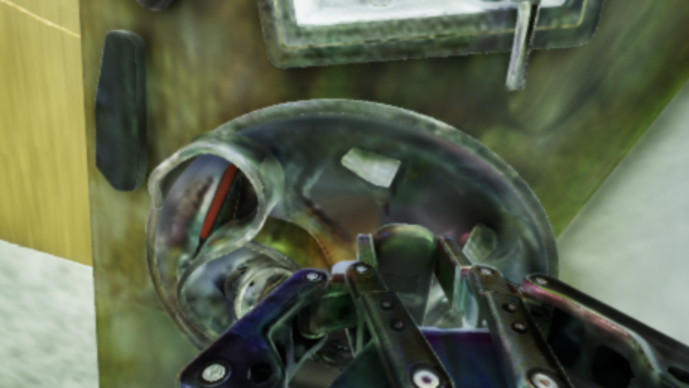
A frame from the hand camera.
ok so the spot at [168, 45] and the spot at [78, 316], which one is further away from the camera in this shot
the spot at [78, 316]
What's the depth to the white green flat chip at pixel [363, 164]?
20.1 cm
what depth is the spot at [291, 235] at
22.1 cm
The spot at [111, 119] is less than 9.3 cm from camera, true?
no
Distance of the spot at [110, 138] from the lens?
20.9 cm
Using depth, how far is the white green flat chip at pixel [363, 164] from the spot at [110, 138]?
16.3 cm
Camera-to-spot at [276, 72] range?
19.5 cm
